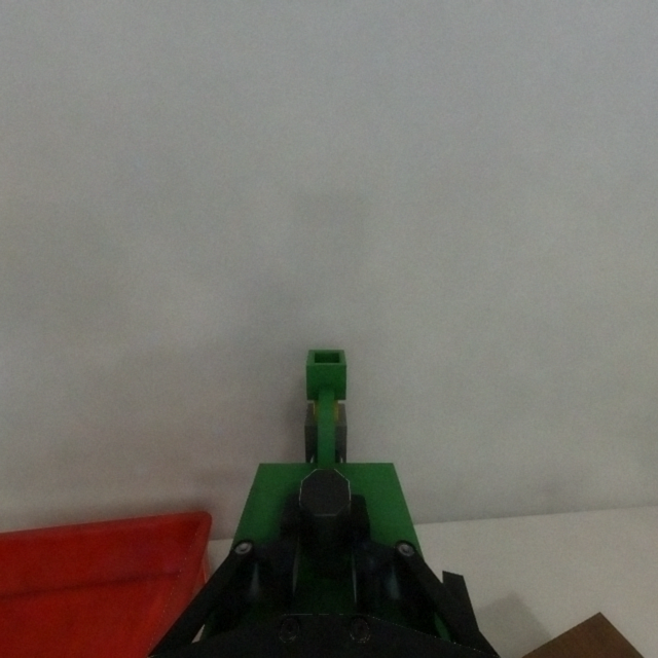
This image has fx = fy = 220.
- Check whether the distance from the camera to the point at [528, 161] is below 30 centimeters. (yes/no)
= Yes.
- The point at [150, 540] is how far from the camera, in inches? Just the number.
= 8.8
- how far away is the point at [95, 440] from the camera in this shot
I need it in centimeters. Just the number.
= 22.2
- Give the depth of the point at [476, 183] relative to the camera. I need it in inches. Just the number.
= 7.1
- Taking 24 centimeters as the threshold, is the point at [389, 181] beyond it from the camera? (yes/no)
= No.
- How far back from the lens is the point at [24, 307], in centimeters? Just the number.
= 18.4
